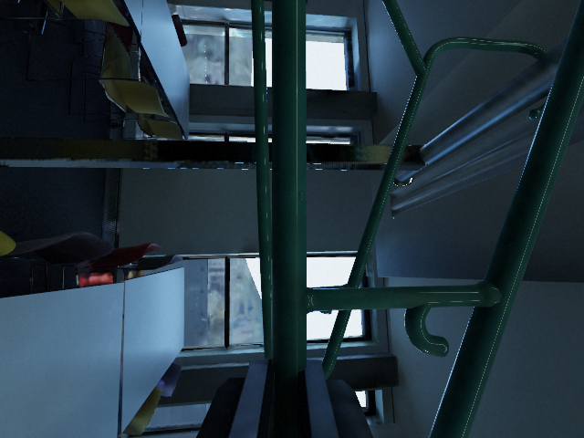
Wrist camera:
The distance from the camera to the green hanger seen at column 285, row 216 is 0.077 m.
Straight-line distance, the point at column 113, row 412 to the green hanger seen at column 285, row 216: 1.893 m.
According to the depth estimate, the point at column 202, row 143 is 0.355 m from the camera.
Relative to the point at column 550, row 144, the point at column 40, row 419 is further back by 0.904 m.
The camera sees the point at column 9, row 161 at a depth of 0.334 m.
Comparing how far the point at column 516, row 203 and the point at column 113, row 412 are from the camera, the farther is the point at column 113, row 412.
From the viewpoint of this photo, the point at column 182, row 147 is 0.352 m away.
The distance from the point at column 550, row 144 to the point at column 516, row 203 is 0.018 m.
